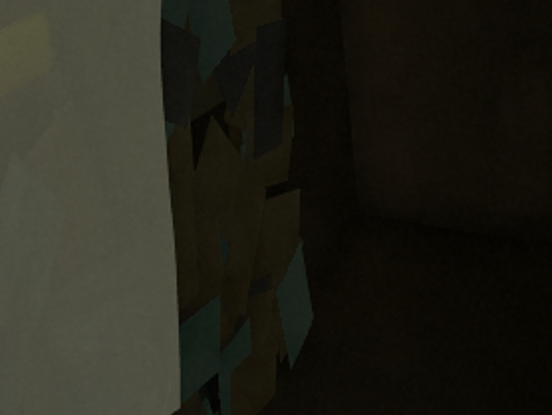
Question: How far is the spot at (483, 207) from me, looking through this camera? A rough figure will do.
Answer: 60 centimetres

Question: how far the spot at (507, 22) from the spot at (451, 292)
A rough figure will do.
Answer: 10 centimetres

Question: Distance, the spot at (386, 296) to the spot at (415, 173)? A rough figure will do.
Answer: 6 centimetres

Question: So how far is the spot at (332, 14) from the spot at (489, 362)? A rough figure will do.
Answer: 14 centimetres

